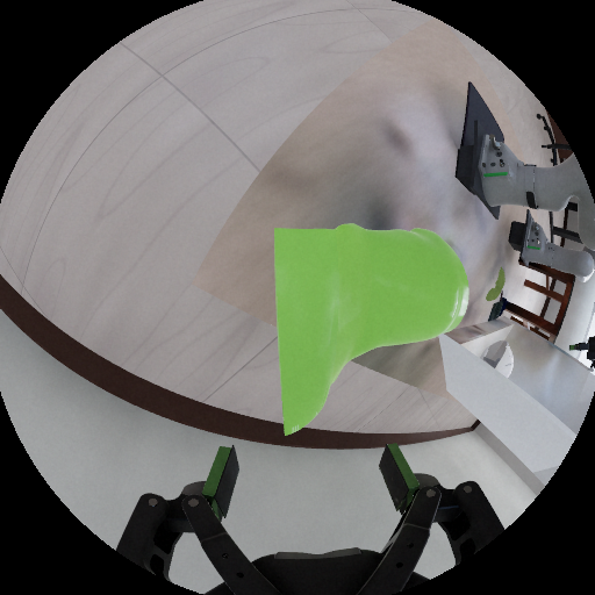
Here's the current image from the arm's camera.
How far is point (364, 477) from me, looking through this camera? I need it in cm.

Approximately 51.7 cm.

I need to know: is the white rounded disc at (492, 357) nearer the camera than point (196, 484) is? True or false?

False

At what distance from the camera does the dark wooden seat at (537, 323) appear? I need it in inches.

Approximately 23.7 in.

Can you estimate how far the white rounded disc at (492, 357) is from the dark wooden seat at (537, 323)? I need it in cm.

~44.8 cm

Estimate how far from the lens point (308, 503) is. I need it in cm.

The depth is 34.9 cm.

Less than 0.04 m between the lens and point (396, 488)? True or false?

False

